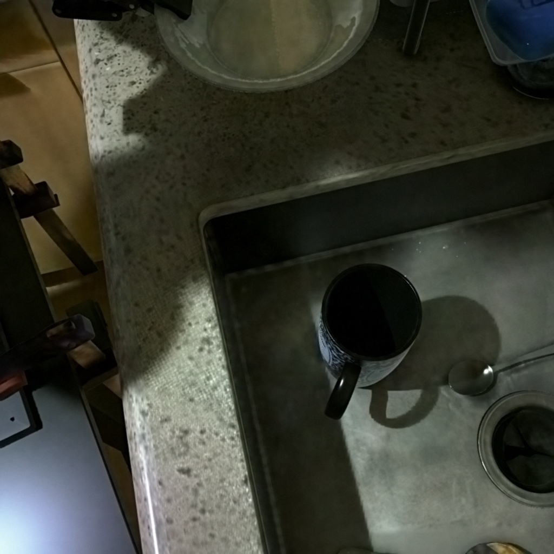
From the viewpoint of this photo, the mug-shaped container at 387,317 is 67.1cm away.
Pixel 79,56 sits 71.4cm from the camera.
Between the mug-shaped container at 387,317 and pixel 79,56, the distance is 42.0cm.
